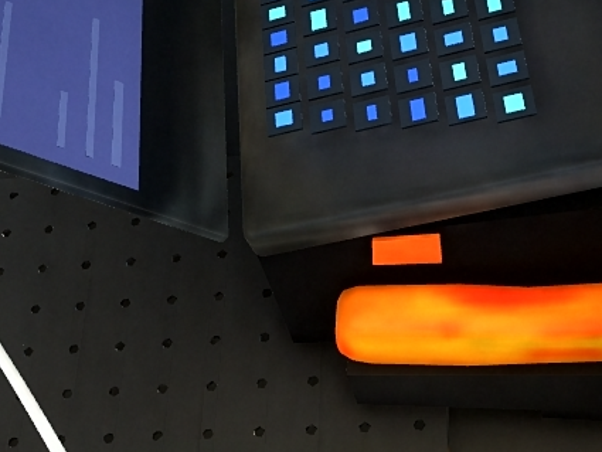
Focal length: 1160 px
Let me check the distance from the spot at (458, 439) to the spot at (442, 271). Measure in metres.
Answer:
0.090
what depth is the spot at (458, 439) at
Measure in metres.
Answer:
0.541
Checking: how far is the spot at (442, 271) from my camera right now? Measure in metres.
Answer:
0.503
Kindly provide the distance between the spot at (592, 95) and the spot at (356, 332). Measure in metres.
Answer:
0.135
Judging by depth only, is the spot at (65, 447) nearer to the viewer than the spot at (356, 332)? Answer yes or no.
Answer:
No
How far does the spot at (523, 162) lie from the point of view of this shot? Measure in metres.
Answer:
0.453
What's the depth to the spot at (592, 95)? Measure in metres.
Answer:
0.461
